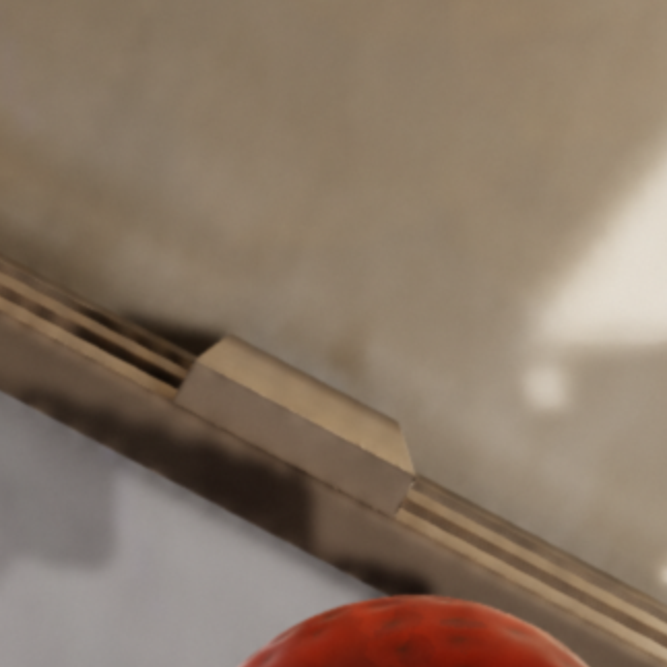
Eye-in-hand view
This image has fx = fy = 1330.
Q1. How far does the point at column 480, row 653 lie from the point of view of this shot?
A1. about 0.105 m

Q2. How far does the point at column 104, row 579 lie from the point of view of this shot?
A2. about 0.214 m

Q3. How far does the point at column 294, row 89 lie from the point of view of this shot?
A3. about 0.203 m

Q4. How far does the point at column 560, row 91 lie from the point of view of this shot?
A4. about 0.203 m

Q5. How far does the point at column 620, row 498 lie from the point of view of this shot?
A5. about 0.207 m

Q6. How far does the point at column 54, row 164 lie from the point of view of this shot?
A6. about 0.204 m

